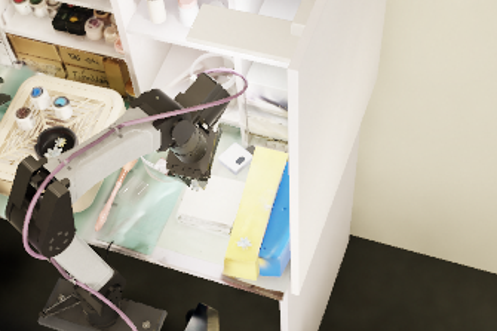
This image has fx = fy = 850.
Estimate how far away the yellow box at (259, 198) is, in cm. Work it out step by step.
Actual size ≈ 26.1 cm
Opposite edges: (238, 277), (272, 150)
Size in the image = √((272 - 238)² + (277 - 150)²) = 131 px
Depth = focal length × actual size / size in the image = 850 × 26.1 / 131 = 169.4 cm
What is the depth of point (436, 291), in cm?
235.4
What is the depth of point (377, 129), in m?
2.012
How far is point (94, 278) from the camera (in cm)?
143.2
